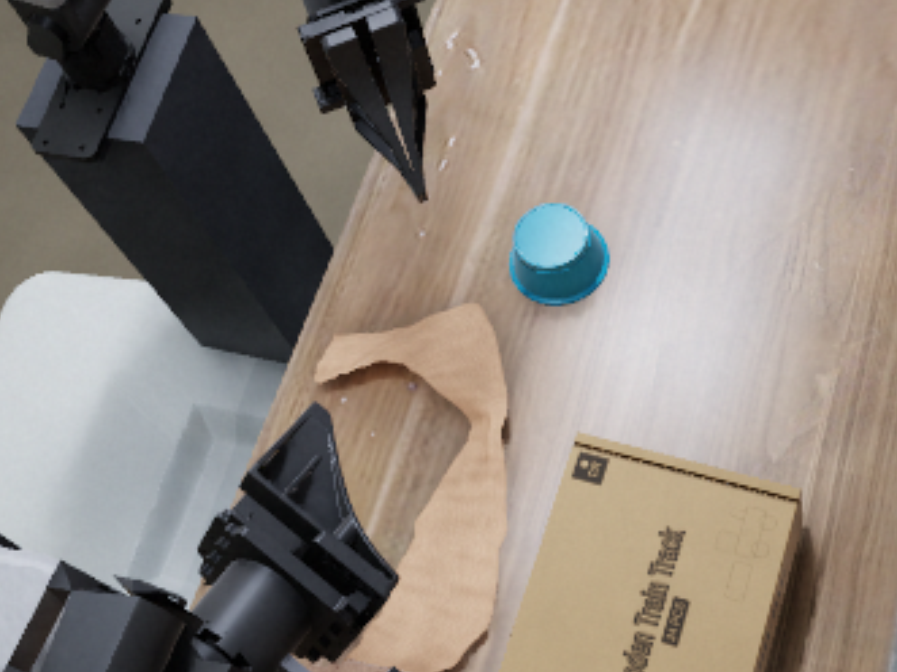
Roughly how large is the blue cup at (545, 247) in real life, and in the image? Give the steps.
Actual size ≈ 7.6 cm
Endpoints: (518, 219), (590, 292)
Apparent size = √((590 − 518)² + (292 − 219)²) = 103 px
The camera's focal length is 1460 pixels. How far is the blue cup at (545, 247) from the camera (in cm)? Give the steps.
Distance from the camera = focal length × actual size ÷ apparent size = 1460 × 7.6 ÷ 103 = 107.7 cm
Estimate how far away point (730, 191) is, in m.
1.097
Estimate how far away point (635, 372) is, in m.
1.051
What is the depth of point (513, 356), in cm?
108.8
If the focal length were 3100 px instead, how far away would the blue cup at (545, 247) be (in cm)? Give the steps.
Distance from the camera = focal length × actual size ÷ apparent size = 3100 × 7.6 ÷ 103 = 228.7 cm
